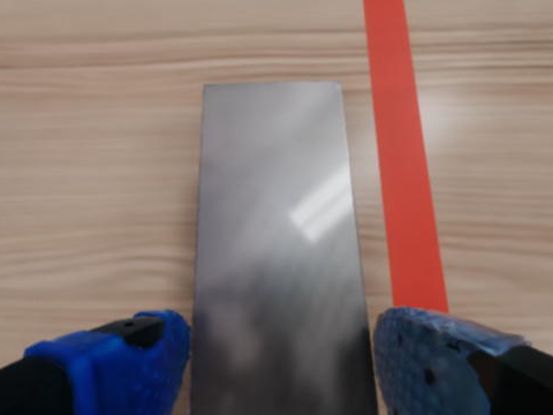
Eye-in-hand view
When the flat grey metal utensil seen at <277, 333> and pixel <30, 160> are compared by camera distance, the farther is pixel <30, 160>.
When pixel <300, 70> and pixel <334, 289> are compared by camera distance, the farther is pixel <300, 70>.
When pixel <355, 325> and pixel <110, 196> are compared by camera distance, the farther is pixel <110, 196>.
